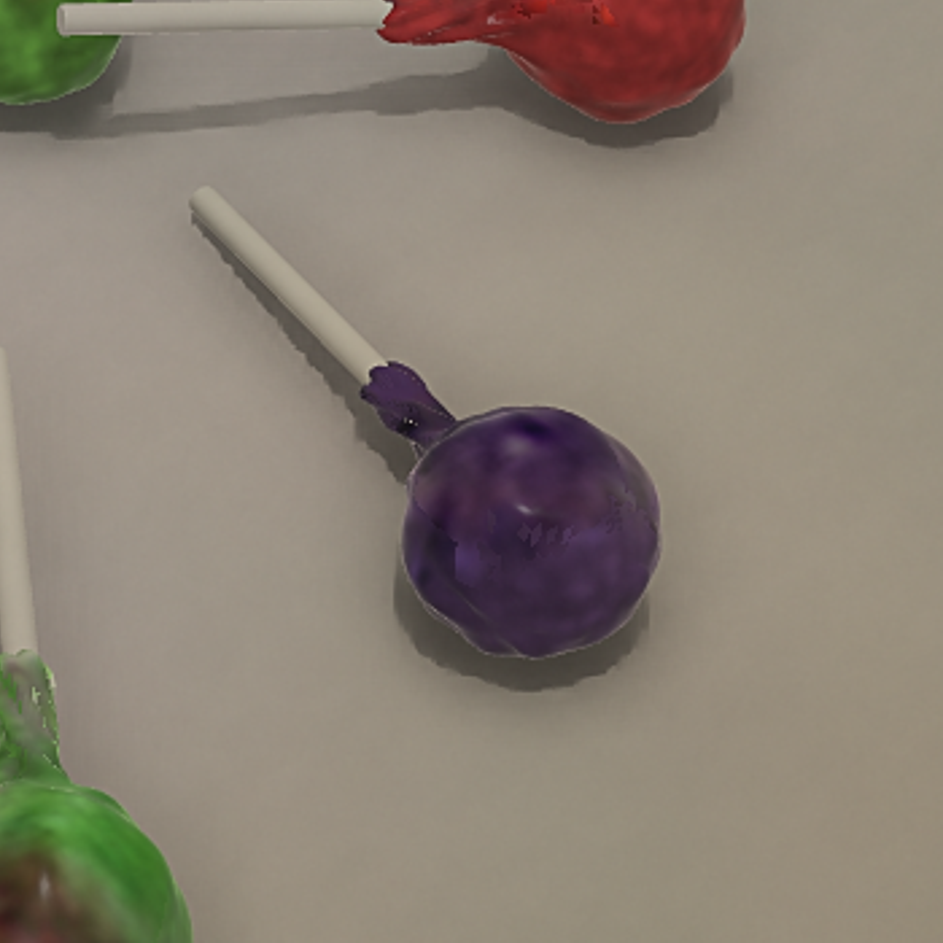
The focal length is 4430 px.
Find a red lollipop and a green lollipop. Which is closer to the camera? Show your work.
Red lollipop: pixel (621, 39), depth ≈ 51.5 cm
Green lollipop: pixel (30, 836), depth ≈ 41.0 cm
Depths: 41.0 < 51.5
Closer to the camera: green lollipop
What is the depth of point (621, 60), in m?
0.52
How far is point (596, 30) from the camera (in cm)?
51.5
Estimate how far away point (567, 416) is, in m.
0.46
